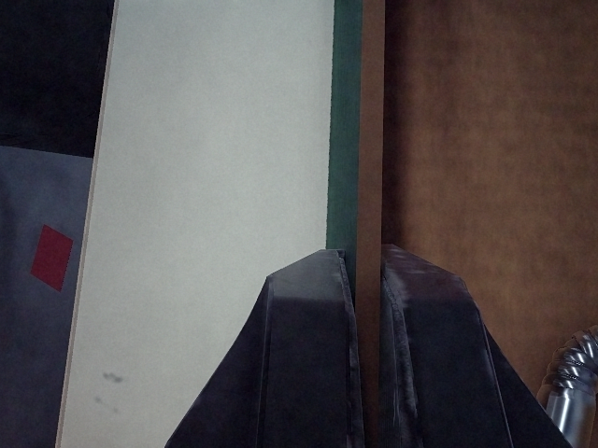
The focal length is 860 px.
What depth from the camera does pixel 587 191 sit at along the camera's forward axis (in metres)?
0.20

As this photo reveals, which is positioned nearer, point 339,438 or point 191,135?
point 339,438

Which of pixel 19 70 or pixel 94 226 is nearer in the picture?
pixel 94 226

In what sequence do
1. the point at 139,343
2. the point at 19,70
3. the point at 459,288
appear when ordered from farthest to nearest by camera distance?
the point at 19,70 → the point at 139,343 → the point at 459,288

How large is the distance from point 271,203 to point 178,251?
0.93 inches

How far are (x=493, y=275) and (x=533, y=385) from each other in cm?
2.5

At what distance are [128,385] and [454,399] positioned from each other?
5.13 inches

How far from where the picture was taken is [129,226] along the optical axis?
19.5cm

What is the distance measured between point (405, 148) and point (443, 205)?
16mm

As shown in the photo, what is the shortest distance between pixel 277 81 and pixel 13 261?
845 mm

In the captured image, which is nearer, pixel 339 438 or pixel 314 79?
pixel 339 438

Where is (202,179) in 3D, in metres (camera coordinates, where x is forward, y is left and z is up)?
(0.198, 0.022, 0.010)

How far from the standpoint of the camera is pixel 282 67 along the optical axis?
20.6cm

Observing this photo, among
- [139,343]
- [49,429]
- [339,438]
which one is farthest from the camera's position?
[49,429]

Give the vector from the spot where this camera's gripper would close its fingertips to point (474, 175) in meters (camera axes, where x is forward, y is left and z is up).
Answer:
(0.088, -0.032, 0.016)

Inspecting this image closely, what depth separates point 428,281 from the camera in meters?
0.09

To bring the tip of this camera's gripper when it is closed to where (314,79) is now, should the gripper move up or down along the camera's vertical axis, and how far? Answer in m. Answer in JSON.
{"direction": "up", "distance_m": 0.039}

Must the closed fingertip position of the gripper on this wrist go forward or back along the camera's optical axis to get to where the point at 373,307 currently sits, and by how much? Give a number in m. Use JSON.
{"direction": "back", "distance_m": 0.020}

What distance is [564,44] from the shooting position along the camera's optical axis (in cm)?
20.5

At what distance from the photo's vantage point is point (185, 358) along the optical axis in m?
0.19

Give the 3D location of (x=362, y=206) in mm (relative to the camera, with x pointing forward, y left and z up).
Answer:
(91, -7, 2)

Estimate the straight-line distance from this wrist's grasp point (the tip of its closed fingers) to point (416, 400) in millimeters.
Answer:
42

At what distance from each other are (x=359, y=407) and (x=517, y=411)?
1.6 cm

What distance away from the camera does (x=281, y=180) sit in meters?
0.20

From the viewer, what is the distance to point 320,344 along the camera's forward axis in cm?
7.2

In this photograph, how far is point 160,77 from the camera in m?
0.20

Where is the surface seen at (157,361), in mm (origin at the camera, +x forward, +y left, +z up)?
(187, 31, -30)
